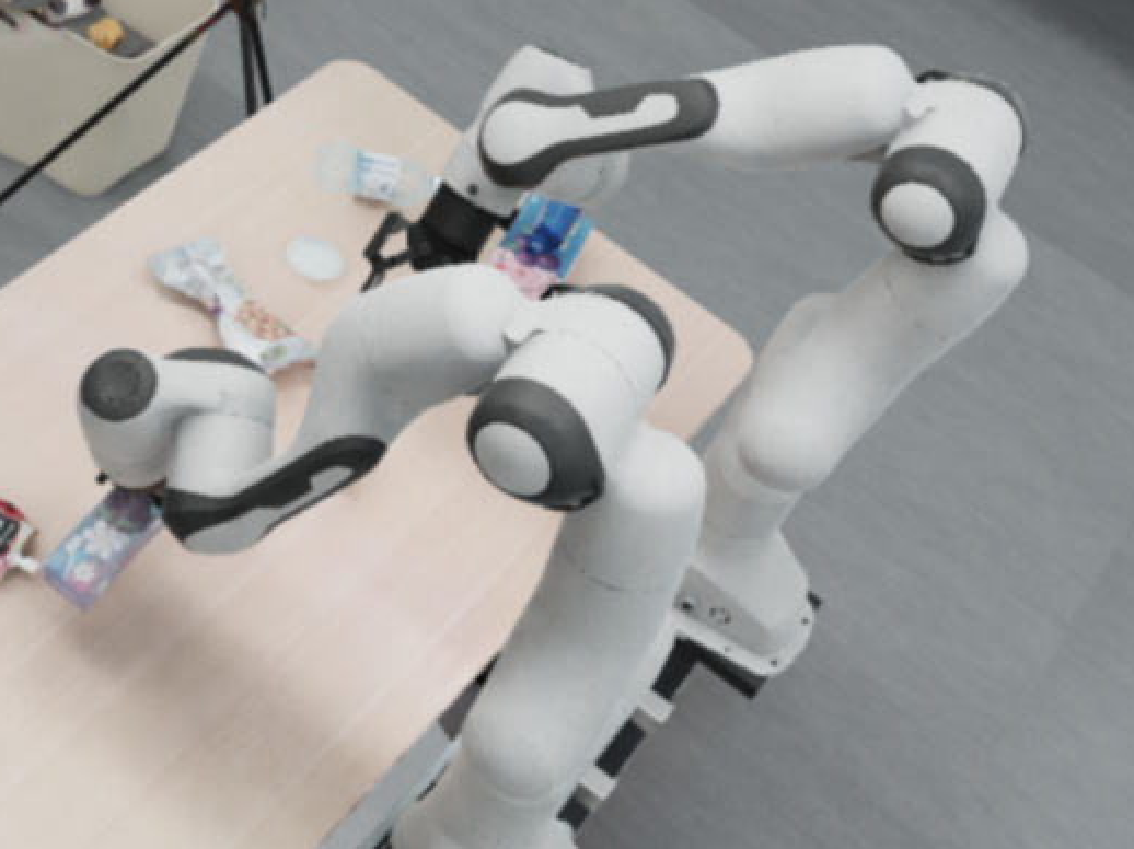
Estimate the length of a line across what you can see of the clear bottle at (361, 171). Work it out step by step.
Real size: about 15.2 cm
Endpoints: (315, 163), (433, 186)
Size in pixels = sqrt((433 - 315)^2 + (186 - 163)^2) = 120 px
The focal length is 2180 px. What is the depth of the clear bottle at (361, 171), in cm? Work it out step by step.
Distance from the camera = focal length * real size / size in pixels = 2180 * 15.2 / 120 = 276.1 cm
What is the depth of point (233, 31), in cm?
400.6
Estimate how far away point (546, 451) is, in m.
1.65
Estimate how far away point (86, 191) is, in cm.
362.3
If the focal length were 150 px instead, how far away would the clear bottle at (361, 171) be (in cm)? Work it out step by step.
Distance from the camera = focal length * real size / size in pixels = 150 * 15.2 / 120 = 19.0 cm
